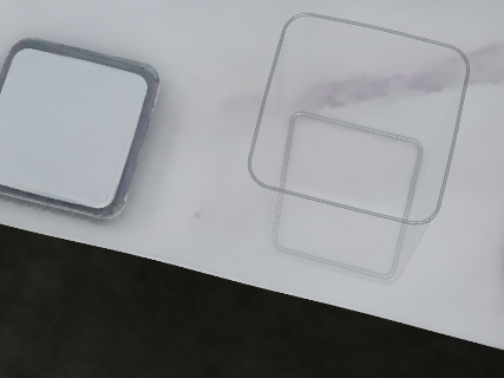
The clear square container has a width of 121 mm.
Looking through the camera, the clear square container is about 996 mm away.
